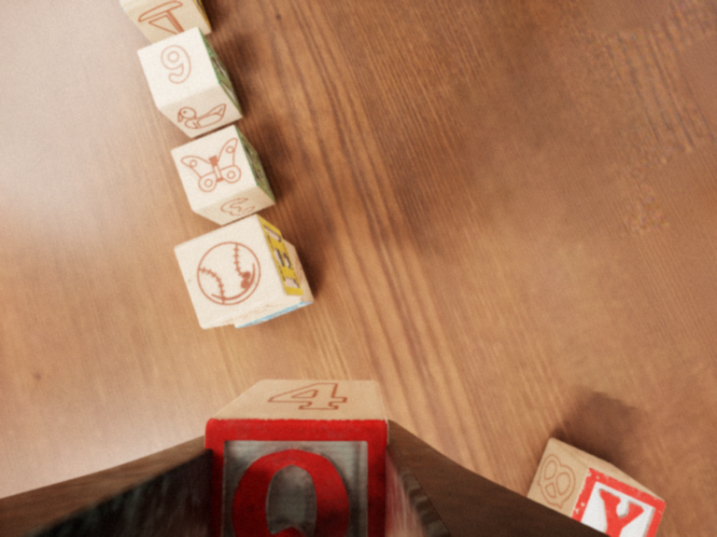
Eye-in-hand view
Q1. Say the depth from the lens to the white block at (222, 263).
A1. 11.4 centimeters or so.

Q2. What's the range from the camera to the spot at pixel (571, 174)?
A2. Maybe 17.3 centimeters.

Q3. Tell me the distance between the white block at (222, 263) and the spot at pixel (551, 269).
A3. About 14.8 centimeters apart.

